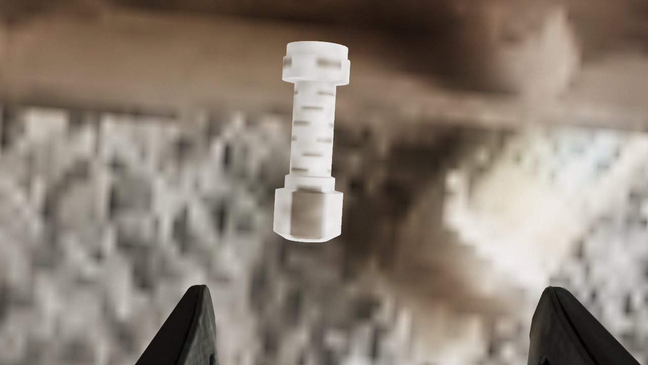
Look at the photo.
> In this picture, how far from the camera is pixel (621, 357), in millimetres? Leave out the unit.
94
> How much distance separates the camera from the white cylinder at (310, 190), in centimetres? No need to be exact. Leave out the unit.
16
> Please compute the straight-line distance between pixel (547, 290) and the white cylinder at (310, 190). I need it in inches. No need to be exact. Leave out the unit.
3
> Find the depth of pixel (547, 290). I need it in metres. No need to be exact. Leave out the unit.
0.11
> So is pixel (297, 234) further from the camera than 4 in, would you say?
Yep.
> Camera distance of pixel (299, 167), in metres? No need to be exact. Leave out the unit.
0.16
